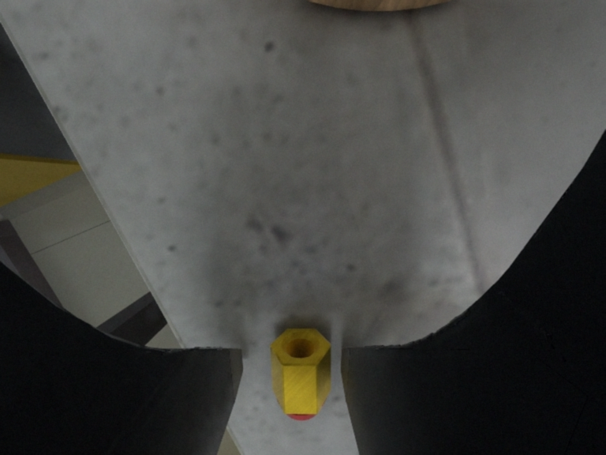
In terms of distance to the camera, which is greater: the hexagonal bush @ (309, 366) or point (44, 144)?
point (44, 144)

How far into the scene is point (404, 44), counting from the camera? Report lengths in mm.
approx. 82mm

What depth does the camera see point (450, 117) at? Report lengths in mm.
approx. 86mm

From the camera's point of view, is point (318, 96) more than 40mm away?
yes

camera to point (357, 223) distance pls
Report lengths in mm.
approx. 94mm

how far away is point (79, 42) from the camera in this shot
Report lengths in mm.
approx. 84mm

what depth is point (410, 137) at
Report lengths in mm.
approx. 87mm

